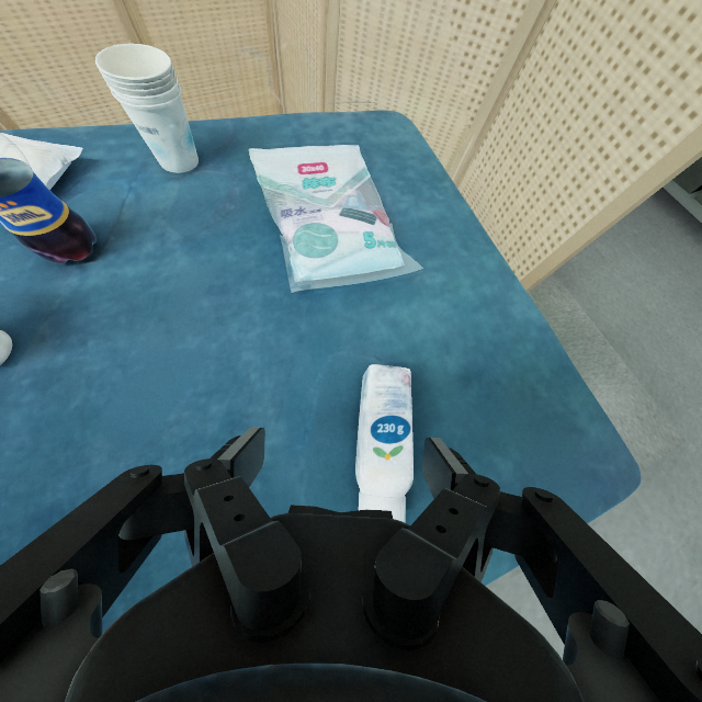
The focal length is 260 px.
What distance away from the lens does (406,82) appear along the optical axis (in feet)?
2.535

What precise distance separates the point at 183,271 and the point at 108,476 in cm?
22.6

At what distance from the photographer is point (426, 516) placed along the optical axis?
0.229ft

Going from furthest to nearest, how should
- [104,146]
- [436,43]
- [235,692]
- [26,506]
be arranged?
[436,43], [104,146], [26,506], [235,692]

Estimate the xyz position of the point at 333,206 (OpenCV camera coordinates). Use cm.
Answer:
(-2.4, -20.1, 36.8)

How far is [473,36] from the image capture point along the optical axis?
65.5 cm

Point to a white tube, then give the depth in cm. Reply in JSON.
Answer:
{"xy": [383, 474], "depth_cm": 22.1}

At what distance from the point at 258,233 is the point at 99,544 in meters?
0.365

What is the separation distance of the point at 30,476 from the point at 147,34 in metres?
1.379

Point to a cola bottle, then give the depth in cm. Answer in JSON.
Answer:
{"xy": [45, 219], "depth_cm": 26.1}

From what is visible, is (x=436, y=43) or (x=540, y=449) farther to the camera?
(x=436, y=43)

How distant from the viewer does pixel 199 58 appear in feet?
3.218

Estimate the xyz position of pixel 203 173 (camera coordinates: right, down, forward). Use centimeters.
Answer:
(-21.6, -25.9, 38.6)

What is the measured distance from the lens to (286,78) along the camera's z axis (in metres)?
1.110

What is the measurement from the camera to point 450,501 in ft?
0.250

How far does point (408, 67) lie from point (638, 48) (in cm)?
52.5

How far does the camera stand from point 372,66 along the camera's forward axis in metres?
0.771

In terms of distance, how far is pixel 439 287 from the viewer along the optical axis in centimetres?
36.1

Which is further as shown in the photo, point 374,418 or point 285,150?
point 285,150
